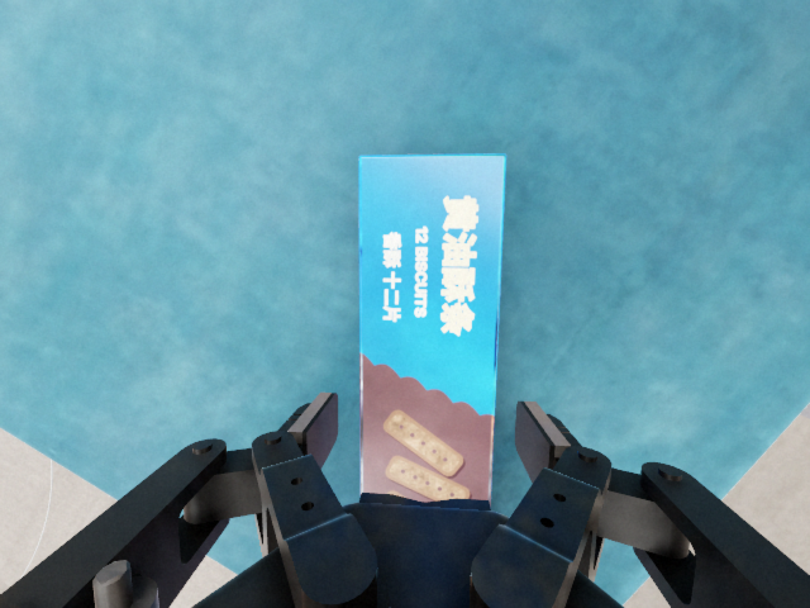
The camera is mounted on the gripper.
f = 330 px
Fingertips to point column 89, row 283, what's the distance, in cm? The Euclidean distance from the gripper fingertips to point column 89, row 283 is 20.1 cm.
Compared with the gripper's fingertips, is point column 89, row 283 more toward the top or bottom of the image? Point column 89, row 283 is nearer the top of the image than the gripper's fingertips.
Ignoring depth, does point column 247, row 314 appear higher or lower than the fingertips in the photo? In the photo, point column 247, row 314 appears higher than the fingertips.
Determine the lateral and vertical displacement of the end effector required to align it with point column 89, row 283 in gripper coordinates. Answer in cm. To line the gripper up with point column 89, row 283 in its own frame, it should move 19.0 cm to the left and 5.6 cm up.
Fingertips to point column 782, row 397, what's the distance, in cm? The Euclidean distance from the gripper fingertips to point column 782, row 397 is 18.2 cm.
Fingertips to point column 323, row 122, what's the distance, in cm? The Euclidean distance from the gripper fingertips to point column 323, row 122 is 15.1 cm.
